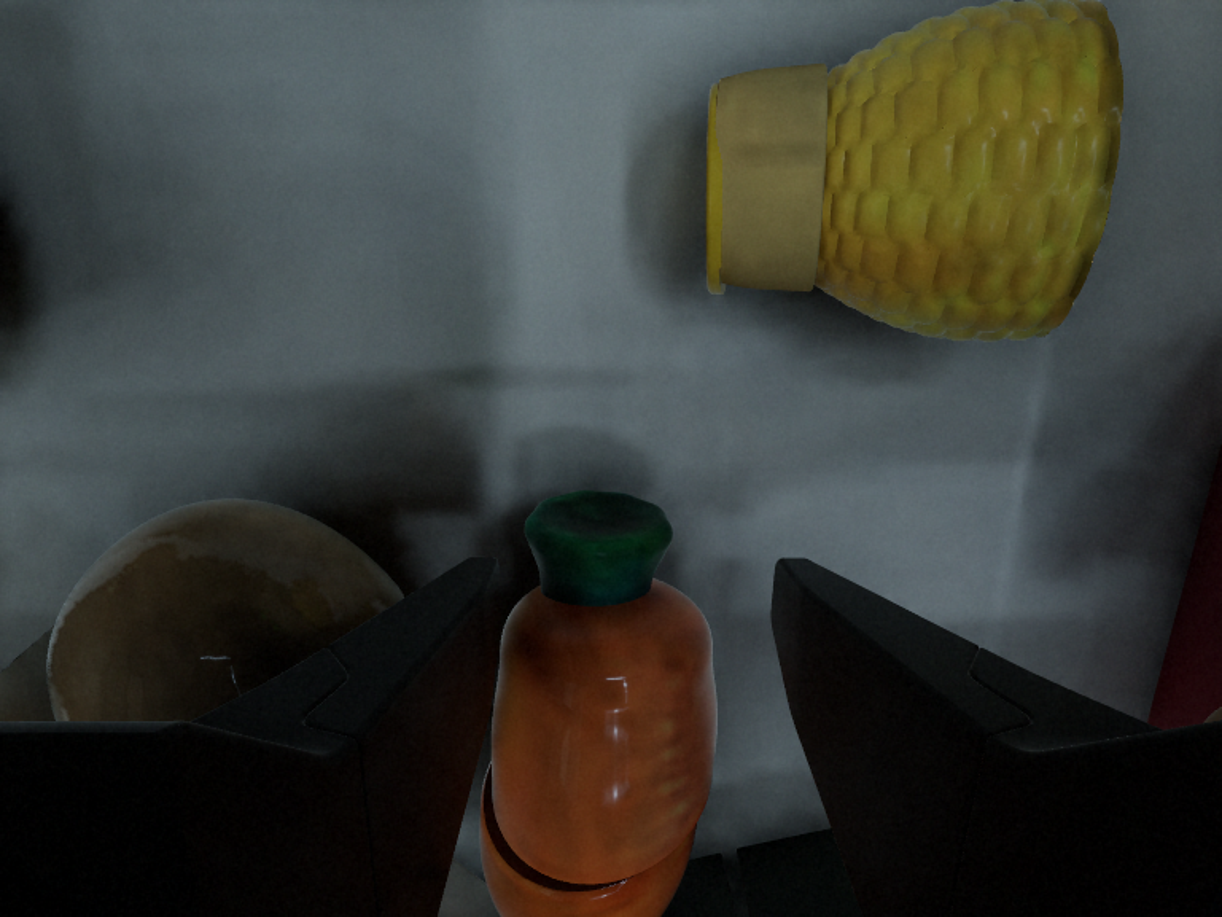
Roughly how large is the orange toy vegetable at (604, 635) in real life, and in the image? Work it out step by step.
Real size: about 5.4 cm
Edge pixels: (604, 492), (604, 883)
Size in pixels = 883 - 492 = 391 px
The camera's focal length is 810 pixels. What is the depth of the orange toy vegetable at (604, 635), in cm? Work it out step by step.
Distance = focal length * real size / size in pixels = 810 * 5.4 / 391 = 11.2 cm
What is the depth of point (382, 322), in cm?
11.8
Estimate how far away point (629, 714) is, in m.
0.105
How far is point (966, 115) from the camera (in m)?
0.080
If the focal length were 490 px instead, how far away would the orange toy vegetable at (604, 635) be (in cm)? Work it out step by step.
Distance = focal length * real size / size in pixels = 490 * 5.4 / 391 = 6.8 cm
